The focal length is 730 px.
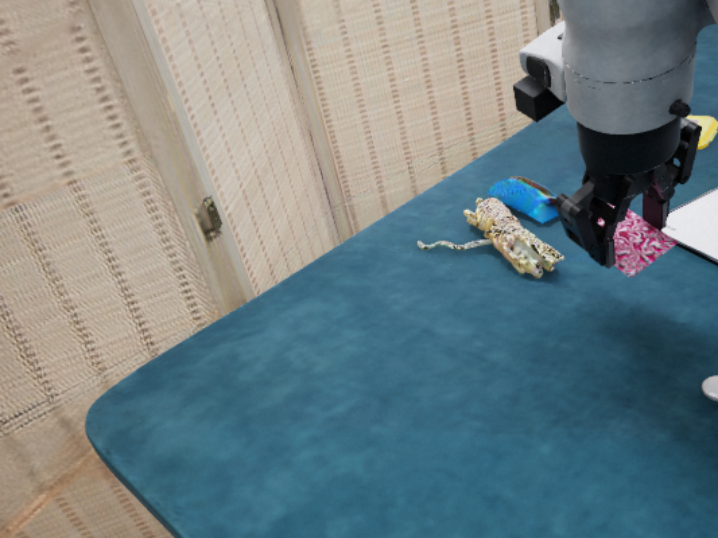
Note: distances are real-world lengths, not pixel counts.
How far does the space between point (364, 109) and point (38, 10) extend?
2.221 ft

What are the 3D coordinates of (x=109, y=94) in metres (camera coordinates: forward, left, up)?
(0.774, 0.263, 0.184)

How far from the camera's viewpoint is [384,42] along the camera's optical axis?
1264mm

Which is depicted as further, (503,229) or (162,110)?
(503,229)

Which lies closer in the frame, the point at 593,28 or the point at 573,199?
the point at 593,28

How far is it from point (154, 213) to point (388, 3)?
62.0cm

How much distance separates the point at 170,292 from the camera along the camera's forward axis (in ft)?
2.929

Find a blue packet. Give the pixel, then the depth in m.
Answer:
[516, 190], 0.935 m

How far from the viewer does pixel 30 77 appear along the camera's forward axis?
2.441 feet

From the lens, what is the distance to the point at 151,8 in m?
0.790

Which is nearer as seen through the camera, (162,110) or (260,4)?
(162,110)

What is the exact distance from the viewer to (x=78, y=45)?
2.441 ft

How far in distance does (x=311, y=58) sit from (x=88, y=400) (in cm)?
67.4

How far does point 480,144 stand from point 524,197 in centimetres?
49.2

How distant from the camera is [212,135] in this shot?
2.949 ft

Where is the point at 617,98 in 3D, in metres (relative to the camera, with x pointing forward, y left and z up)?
(0.489, -0.174, 0.115)

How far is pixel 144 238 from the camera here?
0.854 meters

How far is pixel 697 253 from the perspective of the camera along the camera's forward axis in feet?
2.553
